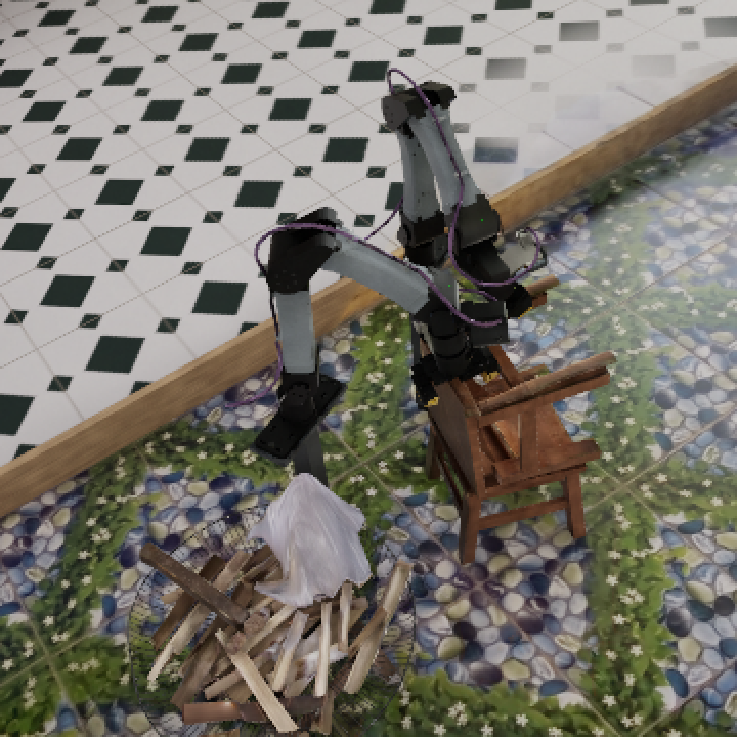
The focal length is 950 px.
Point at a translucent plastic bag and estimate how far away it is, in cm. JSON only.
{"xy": [299, 541], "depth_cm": 165.0}
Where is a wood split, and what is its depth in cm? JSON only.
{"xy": [355, 684], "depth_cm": 157.0}
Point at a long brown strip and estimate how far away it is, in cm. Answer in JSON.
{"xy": [205, 660], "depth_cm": 162.8}
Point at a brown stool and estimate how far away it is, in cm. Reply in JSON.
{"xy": [570, 484], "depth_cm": 187.6}
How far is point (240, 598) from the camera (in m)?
1.697
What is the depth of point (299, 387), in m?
1.631
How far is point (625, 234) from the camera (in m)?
2.614
